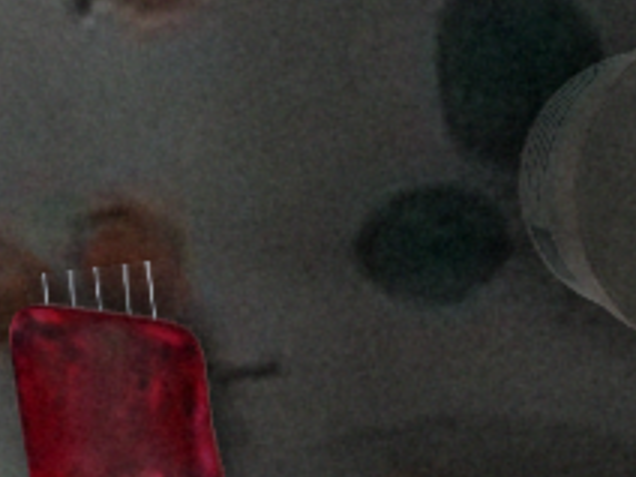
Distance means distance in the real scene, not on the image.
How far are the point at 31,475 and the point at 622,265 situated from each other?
0.11 metres

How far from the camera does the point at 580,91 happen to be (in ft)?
0.68

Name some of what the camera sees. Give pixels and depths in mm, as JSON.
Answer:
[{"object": "small pinkish-red block", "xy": [109, 358], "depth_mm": 219}]

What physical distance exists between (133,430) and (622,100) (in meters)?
0.10

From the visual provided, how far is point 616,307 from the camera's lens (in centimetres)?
18.3

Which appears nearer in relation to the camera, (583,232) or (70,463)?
(583,232)

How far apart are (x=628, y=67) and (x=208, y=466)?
102mm

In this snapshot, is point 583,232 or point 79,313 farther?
point 79,313

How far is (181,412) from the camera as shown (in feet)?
0.72

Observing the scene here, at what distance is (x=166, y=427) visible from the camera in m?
0.22

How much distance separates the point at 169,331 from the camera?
220 mm

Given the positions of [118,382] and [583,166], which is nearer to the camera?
[583,166]

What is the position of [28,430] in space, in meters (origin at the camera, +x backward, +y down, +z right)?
(-0.220, 0.035, -0.052)

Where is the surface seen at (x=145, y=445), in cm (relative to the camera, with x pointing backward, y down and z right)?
(-22.0, 3.7, -3.1)

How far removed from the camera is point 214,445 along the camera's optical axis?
0.22 metres

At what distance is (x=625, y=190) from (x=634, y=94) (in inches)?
0.55

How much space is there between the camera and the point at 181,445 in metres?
0.22

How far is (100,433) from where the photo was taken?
22.0 centimetres
